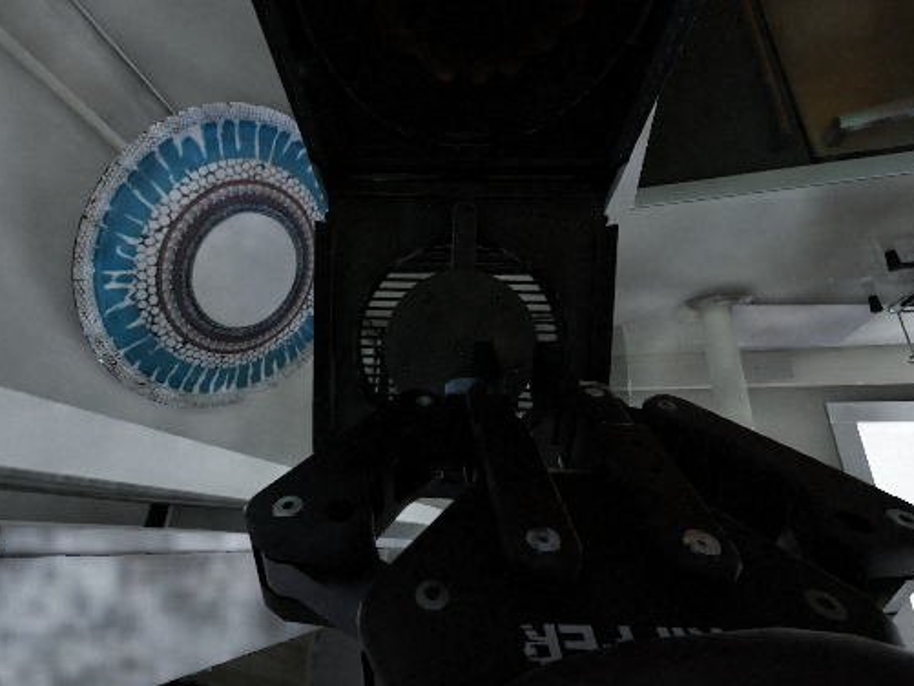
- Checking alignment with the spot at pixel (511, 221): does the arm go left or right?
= right
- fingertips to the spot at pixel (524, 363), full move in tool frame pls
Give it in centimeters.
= right by 1.6; down by 2.2; forward by 4.9
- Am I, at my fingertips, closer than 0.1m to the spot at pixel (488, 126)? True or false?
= false
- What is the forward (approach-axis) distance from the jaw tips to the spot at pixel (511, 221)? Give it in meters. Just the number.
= 0.105
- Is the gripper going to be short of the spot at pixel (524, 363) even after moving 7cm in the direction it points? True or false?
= false
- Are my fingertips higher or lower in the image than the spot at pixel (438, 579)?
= higher
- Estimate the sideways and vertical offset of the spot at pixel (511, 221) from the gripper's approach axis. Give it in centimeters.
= right by 1.3; up by 4.1
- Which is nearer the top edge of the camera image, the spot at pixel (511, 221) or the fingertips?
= the spot at pixel (511, 221)
